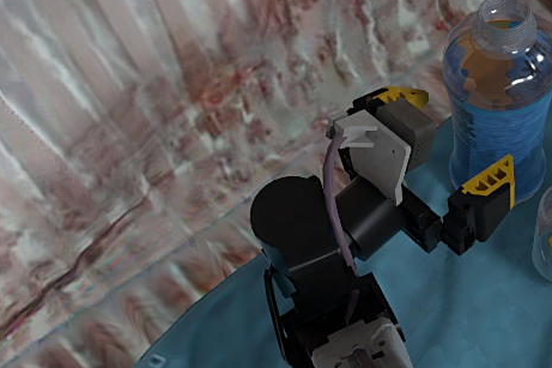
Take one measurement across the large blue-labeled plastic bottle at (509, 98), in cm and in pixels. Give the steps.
True size ≈ 8.3 cm
Opposite edges: (446, 89), (549, 104)
Apparent size = sqrt((549 - 446)^2 + (104 - 89)^2) = 104 px
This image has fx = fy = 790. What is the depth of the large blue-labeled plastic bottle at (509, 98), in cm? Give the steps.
Depth = focal length * true size / apparent size = 790 * 8.3 / 104 = 63.0 cm
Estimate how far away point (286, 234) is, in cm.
54.2
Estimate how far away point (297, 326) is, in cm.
60.3
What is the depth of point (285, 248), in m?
0.54
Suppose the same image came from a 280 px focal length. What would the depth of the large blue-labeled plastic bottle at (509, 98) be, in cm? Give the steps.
Depth = focal length * true size / apparent size = 280 * 8.3 / 104 = 22.3 cm
